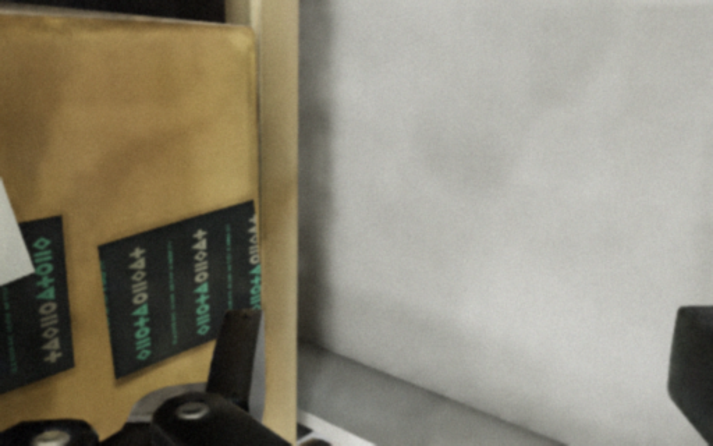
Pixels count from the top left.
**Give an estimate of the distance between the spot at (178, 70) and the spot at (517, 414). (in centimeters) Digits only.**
35.5

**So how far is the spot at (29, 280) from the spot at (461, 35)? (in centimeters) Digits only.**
33.0

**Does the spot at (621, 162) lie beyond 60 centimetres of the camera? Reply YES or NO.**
NO

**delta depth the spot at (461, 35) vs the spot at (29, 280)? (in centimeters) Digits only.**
21.6

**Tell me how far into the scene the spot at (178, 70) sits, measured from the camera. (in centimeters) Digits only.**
33.3

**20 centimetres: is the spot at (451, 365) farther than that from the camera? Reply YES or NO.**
YES

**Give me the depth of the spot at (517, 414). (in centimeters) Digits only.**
54.8

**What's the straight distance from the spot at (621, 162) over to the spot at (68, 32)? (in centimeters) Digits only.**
32.4

